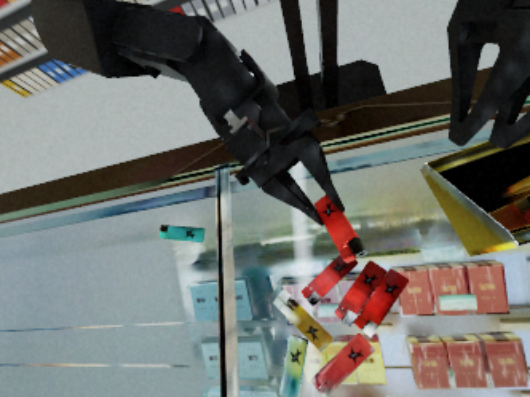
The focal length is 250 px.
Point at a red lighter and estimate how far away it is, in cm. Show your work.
Position in the image: (391, 281)
Edge pixels: (362, 329), (399, 274)
Apparent size = √((399 - 362)² + (329 - 274)²) = 66 px
Real size ≈ 7.8 cm
Depth = focal length · real size / apparent size = 250 · 7.8 / 66 = 29.5 cm
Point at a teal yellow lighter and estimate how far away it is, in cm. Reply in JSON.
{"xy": [286, 393], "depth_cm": 28.9}
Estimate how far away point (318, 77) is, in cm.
122.9
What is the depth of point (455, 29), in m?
0.16
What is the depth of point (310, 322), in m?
0.30
